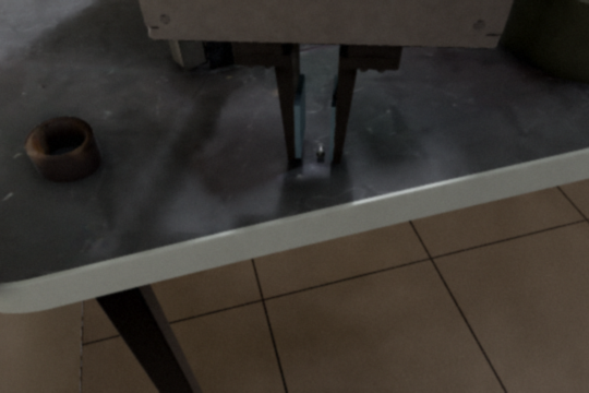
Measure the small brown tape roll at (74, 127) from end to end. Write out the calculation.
Real span ~ 3.9 cm
Opposite edges: (33, 165), (94, 134)
Apparent span = sqrt((94 - 33)**2 + (165 - 134)**2) = 68 px
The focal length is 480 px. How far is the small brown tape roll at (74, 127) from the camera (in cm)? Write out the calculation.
Depth = focal length * real span / apparent span = 480 * 3.9 / 68 = 27.5 cm
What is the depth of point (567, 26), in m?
0.292
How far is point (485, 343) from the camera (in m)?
0.955
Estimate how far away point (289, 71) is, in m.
0.229
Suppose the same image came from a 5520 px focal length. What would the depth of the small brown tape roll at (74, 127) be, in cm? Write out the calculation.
Depth = focal length * real span / apparent span = 5520 * 3.9 / 68 = 316.6 cm
